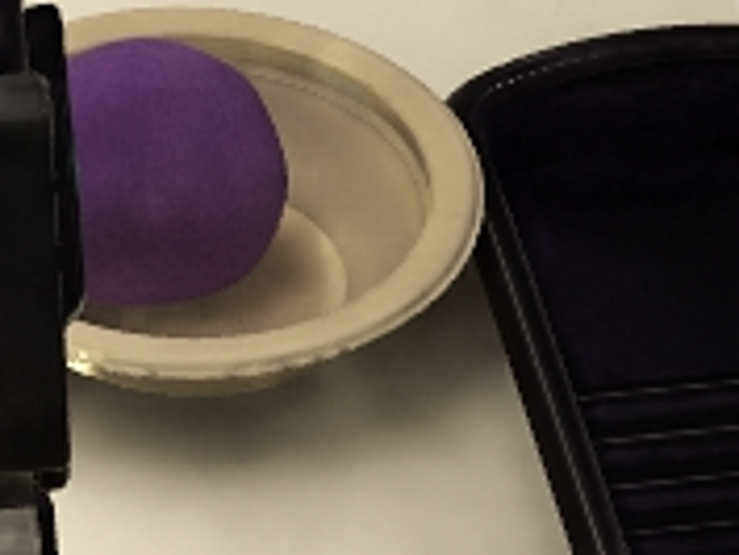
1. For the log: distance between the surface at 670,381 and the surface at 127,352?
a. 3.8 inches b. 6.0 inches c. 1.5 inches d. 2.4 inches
b.
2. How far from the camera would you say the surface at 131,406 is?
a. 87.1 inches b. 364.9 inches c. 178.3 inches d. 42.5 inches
d.
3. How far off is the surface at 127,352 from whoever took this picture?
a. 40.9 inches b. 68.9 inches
a.
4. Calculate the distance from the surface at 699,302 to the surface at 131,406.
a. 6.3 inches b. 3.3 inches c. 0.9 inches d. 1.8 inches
a.
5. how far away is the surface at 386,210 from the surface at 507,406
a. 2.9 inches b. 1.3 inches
a.
